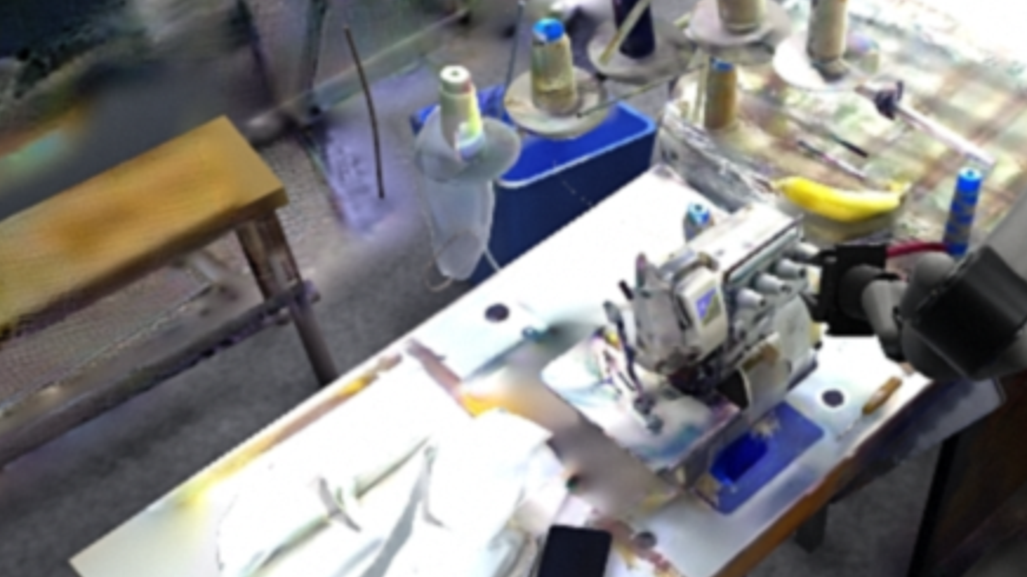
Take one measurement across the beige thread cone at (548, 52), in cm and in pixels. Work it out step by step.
True size ≈ 11.6 cm
Edges: (544, 18), (556, 110)
Size in pixels = √((556 − 544)² + (110 − 18)²) = 93 px
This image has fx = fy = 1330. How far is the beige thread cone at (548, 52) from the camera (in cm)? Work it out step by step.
Distance from the camera = focal length × true size / size in pixels = 1330 × 11.6 / 93 = 165.9 cm
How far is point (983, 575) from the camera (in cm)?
216.7
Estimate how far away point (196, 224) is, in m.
2.41
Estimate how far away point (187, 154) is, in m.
2.51
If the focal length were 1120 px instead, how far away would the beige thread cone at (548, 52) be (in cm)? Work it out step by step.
Distance from the camera = focal length × true size / size in pixels = 1120 × 11.6 / 93 = 139.7 cm
